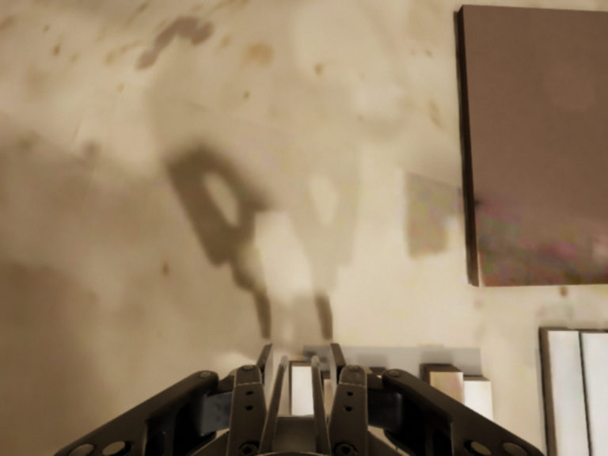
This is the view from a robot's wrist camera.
the white slat at (556, 348) depth value	168 millimeters
depth at the spot at pixel (400, 179)	186 millimeters
the spot at pixel (148, 87) depth from viewpoint	196 millimeters
distance from camera to the spot at pixel (582, 102)	182 millimeters
depth to the spot at pixel (12, 419)	172 millimeters
